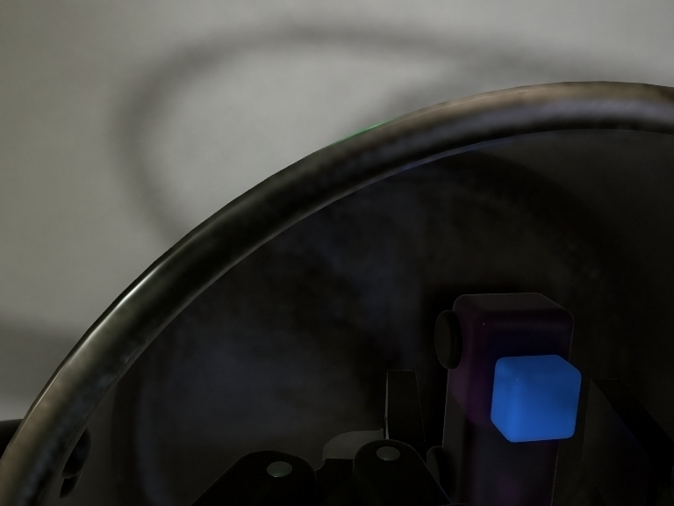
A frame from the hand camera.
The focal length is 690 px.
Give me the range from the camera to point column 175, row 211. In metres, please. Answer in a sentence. The camera sees point column 175, row 211 at a depth of 0.155 meters.
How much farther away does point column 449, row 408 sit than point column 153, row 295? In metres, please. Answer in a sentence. Seen from the camera, point column 449, row 408 lies further off than point column 153, row 295 by about 0.093 meters.
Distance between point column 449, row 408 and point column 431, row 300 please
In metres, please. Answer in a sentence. Measured in 3D, the distance from point column 449, row 408 to point column 431, row 300 is 0.026 meters.
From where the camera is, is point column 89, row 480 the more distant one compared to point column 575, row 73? no
